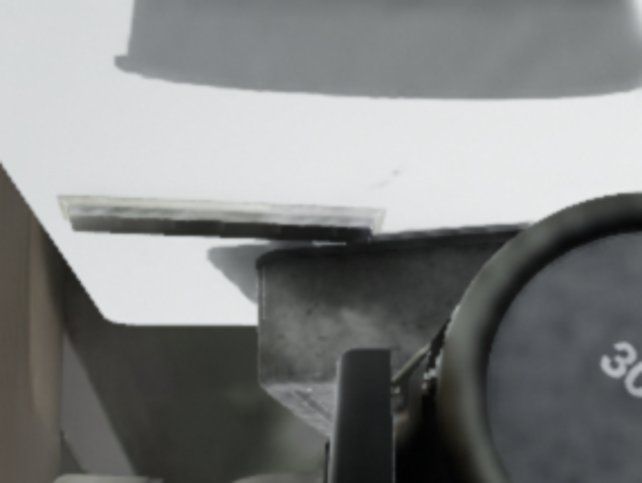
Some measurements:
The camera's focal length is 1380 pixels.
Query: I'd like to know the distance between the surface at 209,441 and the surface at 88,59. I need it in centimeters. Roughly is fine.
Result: ~125 cm
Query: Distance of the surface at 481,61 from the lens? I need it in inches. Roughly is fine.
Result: ~8 in
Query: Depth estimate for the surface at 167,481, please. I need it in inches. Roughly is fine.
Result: ~56 in
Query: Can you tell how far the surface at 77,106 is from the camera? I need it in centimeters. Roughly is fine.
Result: ~23 cm
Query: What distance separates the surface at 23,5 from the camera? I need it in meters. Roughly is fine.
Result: ~0.20 m
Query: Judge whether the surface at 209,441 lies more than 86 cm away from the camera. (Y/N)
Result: Y
